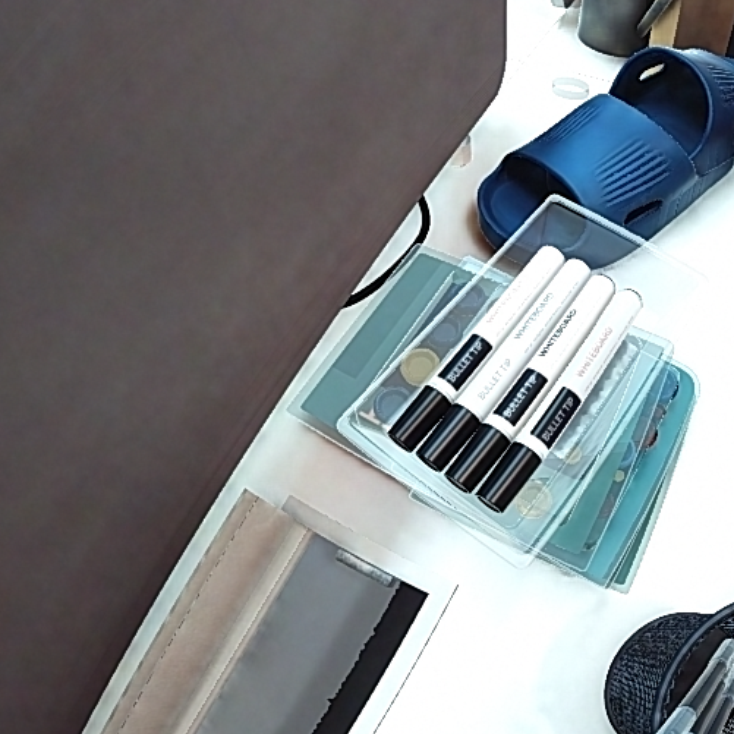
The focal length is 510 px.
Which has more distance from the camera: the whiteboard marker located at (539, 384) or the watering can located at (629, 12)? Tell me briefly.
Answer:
Probably the watering can.
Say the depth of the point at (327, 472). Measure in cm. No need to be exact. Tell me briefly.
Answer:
Maybe 31 cm.
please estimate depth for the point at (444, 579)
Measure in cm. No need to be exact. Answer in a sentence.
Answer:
The point at (444, 579) sits about 27 cm away.
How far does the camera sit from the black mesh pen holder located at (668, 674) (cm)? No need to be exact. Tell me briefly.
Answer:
Close to 14 cm.
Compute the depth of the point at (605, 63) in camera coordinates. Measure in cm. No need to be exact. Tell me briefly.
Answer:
46 cm.
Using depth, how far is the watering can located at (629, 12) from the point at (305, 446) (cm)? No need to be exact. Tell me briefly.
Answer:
Roughly 55 cm in a straight line.
